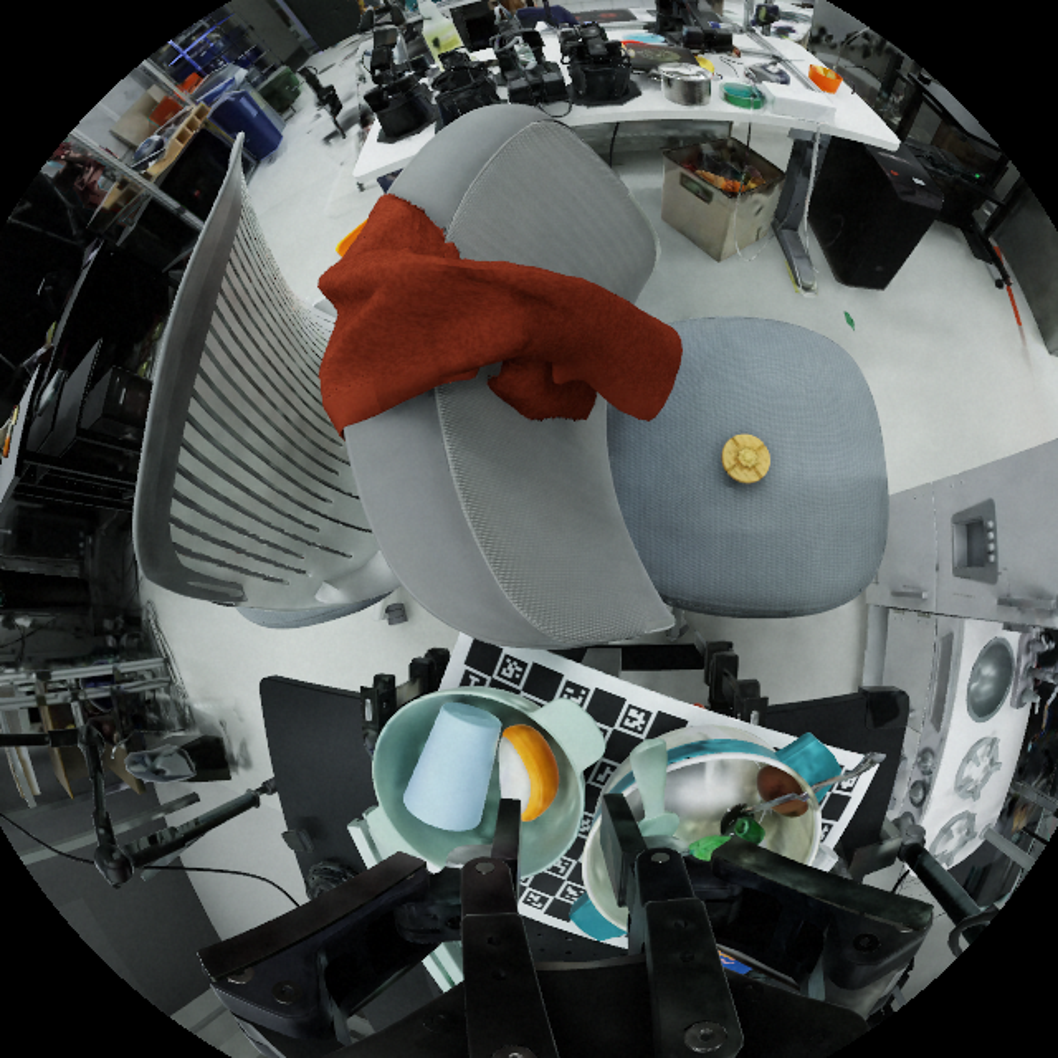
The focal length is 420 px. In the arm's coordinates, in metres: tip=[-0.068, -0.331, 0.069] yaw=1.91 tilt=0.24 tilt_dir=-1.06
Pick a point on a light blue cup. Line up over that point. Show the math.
Light blue cup: at (450, 792)
Going straight down, the gripper lands at: (582, 752)
Offset right in the image ≈ -0.069 m
Offset up in the image ≈ -0.033 m
Image right, in the arm's axes = (cos(yaw), sin(yaw)) = (cos(1.91), sin(1.91)) = (-0.333, 0.943)
Image up, in the arm's axes = (-sin(yaw), cos(yaw)) = (-0.943, -0.333)
Move = offset right · image right + offset up · image up = -0.069 · (-0.333, 0.943) + (-0.033) · (-0.943, -0.333) = (0.054, -0.054) m
New position = tip + move = (-0.068, -0.331) + (0.054, -0.054) = (-0.014, -0.385) m
Length of the move = √(0.054² + (-0.054)²) = 0.076 m
Already lined up (within 0.02 m)? 0.076 ≥ 0.02, so no
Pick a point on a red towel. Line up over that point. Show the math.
Red towel: at (453, 329)
Going straight down, the gripper lands at: (582, 752)
Offset right in the image ≈ -0.054 m
Offset up in the image ≈ 0.199 m
Image right, in the arm's axes = (cos(yaw), sin(yaw)) = (cos(1.91), sin(1.91)) = (-0.333, 0.943)
Image up, in the arm's axes = (-sin(yaw), cos(yaw)) = (-0.943, -0.333)
Move = offset right · image right + offset up · image up = -0.054 · (-0.333, 0.943) + 0.199 · (-0.943, -0.333) = (-0.170, -0.117) m
New position = tip + move = (-0.068, -0.331) + (-0.170, -0.117) = (-0.238, -0.448) m
Length of the move = √((-0.170)² + (-0.117)²) = 0.206 m
Already lined up (within 0.02 m)? 0.206 ≥ 0.02, so no
